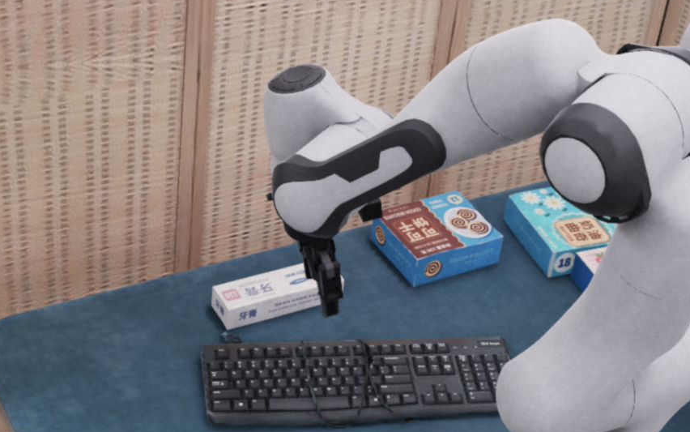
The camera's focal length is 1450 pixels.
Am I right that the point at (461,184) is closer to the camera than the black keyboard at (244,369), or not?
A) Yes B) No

B)

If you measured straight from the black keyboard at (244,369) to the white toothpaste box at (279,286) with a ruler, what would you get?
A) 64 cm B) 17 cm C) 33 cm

B)

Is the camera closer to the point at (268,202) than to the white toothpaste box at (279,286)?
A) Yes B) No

B)

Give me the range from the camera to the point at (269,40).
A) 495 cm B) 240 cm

B)

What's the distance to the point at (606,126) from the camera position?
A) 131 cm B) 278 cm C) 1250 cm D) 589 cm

A)

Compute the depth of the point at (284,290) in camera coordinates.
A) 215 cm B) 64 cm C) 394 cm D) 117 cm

A)

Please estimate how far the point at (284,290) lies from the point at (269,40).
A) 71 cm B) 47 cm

B)

